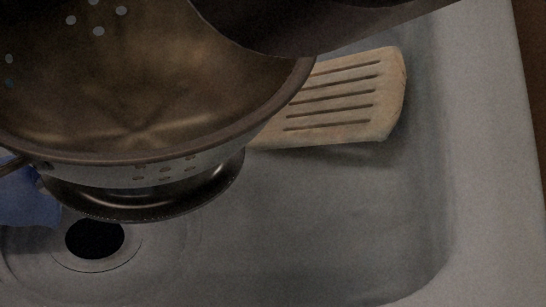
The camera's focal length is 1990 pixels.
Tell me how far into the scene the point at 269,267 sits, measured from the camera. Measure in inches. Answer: 23.2 inches from the camera.
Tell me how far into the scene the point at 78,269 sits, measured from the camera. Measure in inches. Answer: 23.6 inches from the camera.
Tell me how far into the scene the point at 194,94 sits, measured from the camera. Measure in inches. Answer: 21.8 inches from the camera.
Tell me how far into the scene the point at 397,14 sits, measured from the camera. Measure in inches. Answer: 7.3 inches from the camera.
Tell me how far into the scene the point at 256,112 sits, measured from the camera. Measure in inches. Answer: 19.7 inches from the camera.
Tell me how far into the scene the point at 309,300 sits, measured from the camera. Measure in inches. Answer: 22.8 inches from the camera.
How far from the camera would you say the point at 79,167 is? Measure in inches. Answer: About 19.6 inches.
